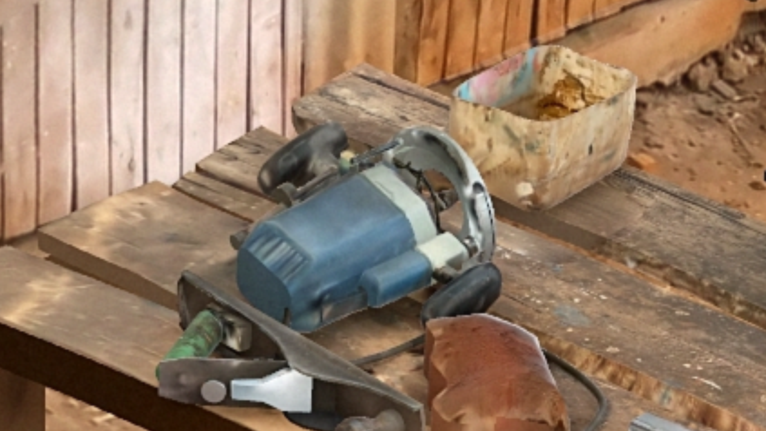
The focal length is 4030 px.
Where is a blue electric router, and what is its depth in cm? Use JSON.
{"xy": [330, 245], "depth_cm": 370.7}
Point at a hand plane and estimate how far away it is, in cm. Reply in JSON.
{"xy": [301, 381], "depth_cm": 357.8}
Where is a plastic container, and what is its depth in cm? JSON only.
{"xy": [547, 129], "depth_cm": 392.3}
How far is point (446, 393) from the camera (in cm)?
357.0
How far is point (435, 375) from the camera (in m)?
3.606
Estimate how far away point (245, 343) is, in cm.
366.6
